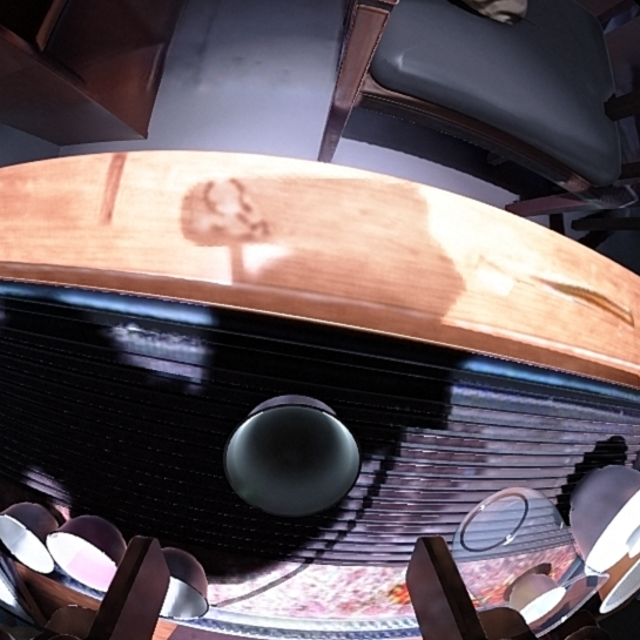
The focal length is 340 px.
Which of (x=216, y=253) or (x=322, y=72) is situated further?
(x=322, y=72)

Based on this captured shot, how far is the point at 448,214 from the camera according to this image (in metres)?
0.194

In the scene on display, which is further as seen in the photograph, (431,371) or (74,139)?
(74,139)

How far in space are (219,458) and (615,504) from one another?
254 mm

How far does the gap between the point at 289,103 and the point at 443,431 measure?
90.2cm

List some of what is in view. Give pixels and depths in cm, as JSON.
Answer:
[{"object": "white lidded cup", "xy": [603, 509], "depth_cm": 14.3}, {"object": "chair", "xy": [630, 223], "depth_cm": 64.0}]

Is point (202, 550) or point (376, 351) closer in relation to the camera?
point (376, 351)

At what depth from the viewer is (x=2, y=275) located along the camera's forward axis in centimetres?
17.4

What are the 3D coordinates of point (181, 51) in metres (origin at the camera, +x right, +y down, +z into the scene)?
(-0.382, -0.813, 0.722)

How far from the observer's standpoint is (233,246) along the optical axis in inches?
7.40

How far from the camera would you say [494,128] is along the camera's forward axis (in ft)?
1.473

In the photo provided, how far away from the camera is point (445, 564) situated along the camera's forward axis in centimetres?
6.4

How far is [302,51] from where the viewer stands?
0.756 metres

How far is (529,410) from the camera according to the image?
175 mm

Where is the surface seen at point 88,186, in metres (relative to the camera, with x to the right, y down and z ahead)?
(-0.147, -0.092, 0.172)

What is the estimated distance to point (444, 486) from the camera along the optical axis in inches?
6.89

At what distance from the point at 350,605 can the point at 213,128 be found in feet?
3.252

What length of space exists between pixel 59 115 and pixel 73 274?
0.710m
